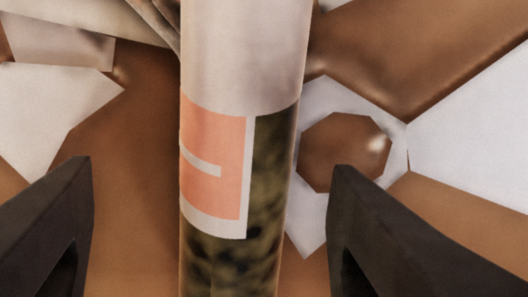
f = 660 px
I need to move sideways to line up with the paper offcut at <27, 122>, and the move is 3.4 centimeters to the left.
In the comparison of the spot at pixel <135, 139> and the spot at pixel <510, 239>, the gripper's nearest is the spot at pixel <135, 139>.
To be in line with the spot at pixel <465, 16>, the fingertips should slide 4.6 centimeters to the right.
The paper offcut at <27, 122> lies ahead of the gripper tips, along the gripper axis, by 1.2 centimeters.
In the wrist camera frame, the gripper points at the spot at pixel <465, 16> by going up.
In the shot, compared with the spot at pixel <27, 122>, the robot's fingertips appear lower.
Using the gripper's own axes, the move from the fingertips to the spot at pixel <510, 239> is 6.0 centimeters to the right, 2.1 centimeters down and 0.8 centimeters forward.
